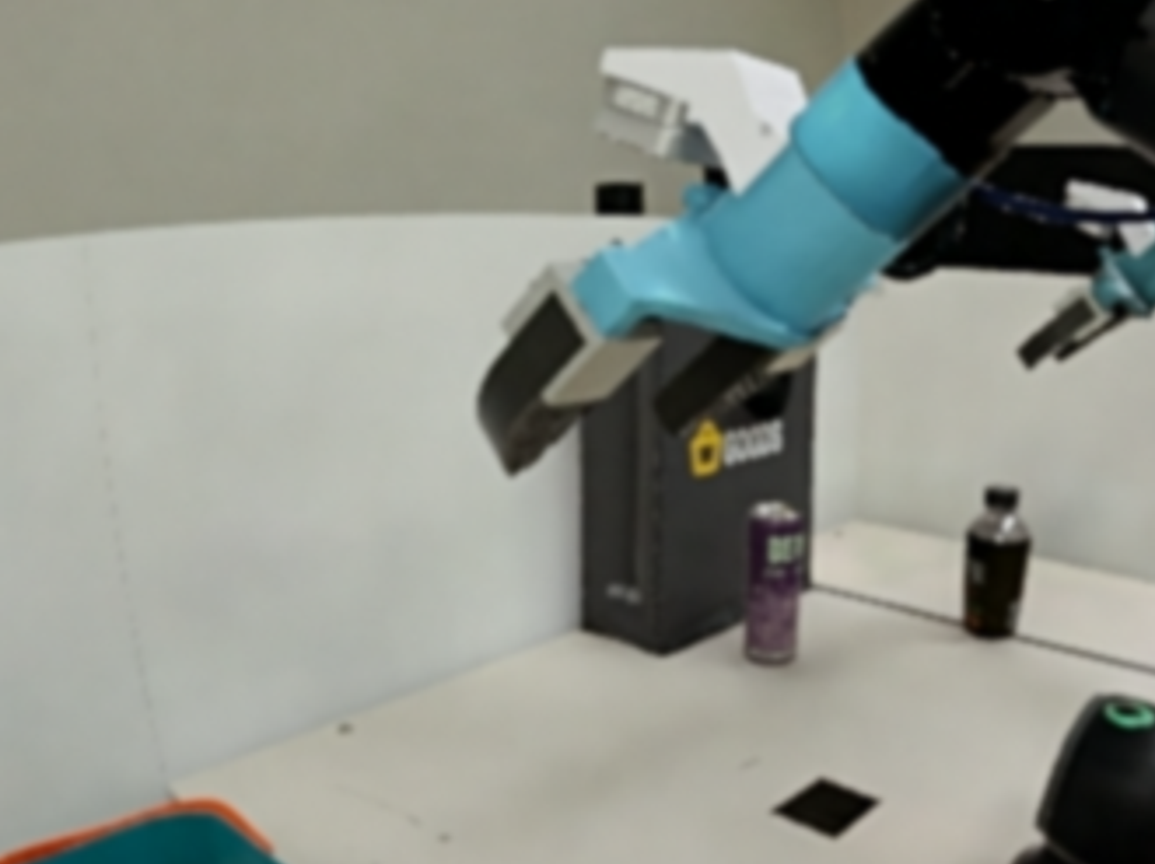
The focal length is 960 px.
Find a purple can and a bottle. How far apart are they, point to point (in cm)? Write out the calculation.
Purple can: at (771, 603), depth ≈ 91.6 cm
Bottle: at (988, 589), depth ≈ 94.3 cm
Difference in the image plane ≈ 24.5 cm
Depth difference = 94.3 − 91.6 = 2.7 cm
Total distance = √(difference in the image plane² + depth difference²) = √(24.5² + 2.7²) = 24.6 cm
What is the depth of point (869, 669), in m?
0.924
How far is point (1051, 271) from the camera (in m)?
1.395
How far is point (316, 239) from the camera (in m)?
0.747
